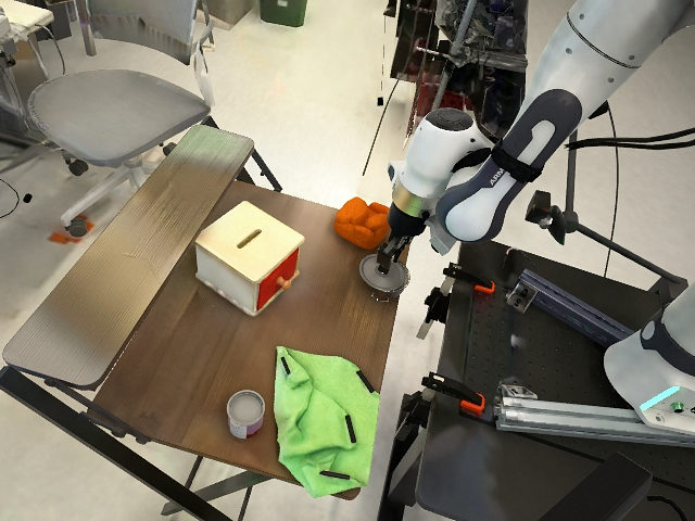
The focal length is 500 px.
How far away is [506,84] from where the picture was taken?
2174 mm

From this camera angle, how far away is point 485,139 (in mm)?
773

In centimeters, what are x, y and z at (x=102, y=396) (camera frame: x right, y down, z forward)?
(-39.5, 22.0, 81.2)

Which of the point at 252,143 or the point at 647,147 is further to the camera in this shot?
the point at 252,143

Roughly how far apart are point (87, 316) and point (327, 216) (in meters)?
0.574

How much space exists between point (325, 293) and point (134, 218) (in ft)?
1.269

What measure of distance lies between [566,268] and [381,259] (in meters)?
0.449

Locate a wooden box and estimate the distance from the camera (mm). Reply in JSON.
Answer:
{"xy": [242, 272], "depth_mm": 885}

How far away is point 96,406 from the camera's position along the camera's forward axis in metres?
0.722

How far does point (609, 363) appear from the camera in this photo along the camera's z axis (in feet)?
2.827

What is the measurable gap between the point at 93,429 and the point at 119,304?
0.646ft

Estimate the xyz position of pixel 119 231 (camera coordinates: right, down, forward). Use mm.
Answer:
(-397, -50, 877)

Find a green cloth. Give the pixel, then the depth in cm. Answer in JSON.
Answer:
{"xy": [326, 419], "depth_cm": 83.9}

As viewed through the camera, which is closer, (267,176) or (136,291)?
(136,291)

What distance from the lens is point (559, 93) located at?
0.603 m

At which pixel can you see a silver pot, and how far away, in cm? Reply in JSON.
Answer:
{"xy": [400, 291], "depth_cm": 103.8}

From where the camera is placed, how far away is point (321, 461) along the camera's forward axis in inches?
31.35

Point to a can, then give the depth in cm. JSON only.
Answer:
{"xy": [242, 419], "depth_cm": 77.8}

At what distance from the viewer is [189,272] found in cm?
100.3

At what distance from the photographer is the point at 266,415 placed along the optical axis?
83.8 cm

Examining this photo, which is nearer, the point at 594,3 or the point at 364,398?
the point at 594,3
